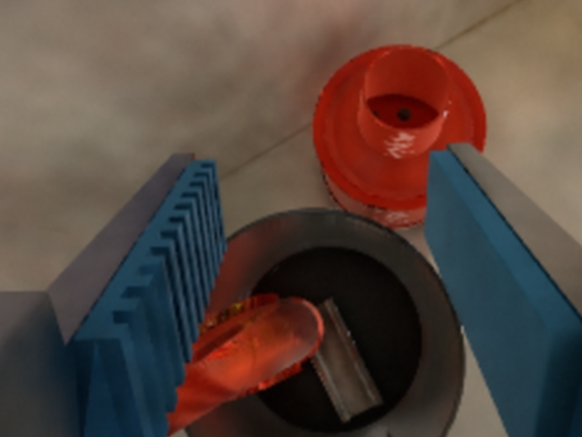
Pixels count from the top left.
Input: How much more remote from the camera is the point at x=385, y=351 than the point at x=154, y=322? [centimetres]
Output: 31.6
Input: Which object lies further away from the lens, the point at x=114, y=206 or the point at x=252, y=307?
Output: point at x=114, y=206
Input: Say how far the point at x=252, y=307 is from the point at x=114, y=206. [centimetres]
Output: 15.7
Input: camera to the point at x=260, y=423 distance pls
[centimetres]
Output: 32.8
Input: I need to know: is the point at x=351, y=411 over 50 cm from the camera?
Output: no
Input: depth of the point at x=383, y=317
[centimetres]
Output: 37.2
